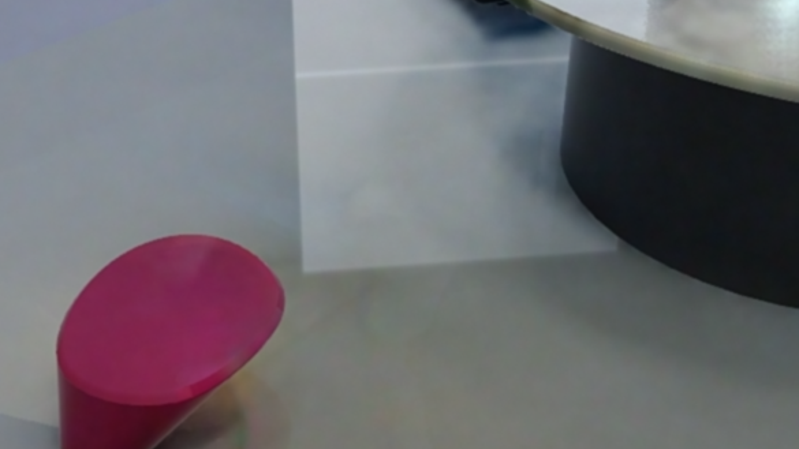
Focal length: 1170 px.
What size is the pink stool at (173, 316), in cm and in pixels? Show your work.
Physical span ≈ 24.4 cm
Edge pixels: (58, 421), (247, 249)
Span in pixels = √((247 − 58)² + (421 − 249)²) = 256 px
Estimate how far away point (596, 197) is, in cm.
132.1
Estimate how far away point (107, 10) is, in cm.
185.9
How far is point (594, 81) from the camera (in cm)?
127.5
